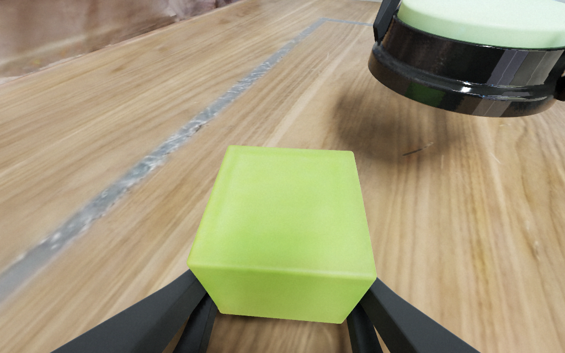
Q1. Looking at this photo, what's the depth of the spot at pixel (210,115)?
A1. The spot at pixel (210,115) sits about 0.243 metres away.

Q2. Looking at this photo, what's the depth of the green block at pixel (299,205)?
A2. The green block at pixel (299,205) sits about 0.082 metres away.

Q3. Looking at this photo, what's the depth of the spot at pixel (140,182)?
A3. The spot at pixel (140,182) sits about 0.178 metres away.

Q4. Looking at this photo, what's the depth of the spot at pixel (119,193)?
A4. The spot at pixel (119,193) sits about 0.171 metres away.

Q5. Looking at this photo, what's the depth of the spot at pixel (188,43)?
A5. The spot at pixel (188,43) sits about 0.391 metres away.

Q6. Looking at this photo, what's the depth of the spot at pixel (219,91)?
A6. The spot at pixel (219,91) sits about 0.277 metres away.

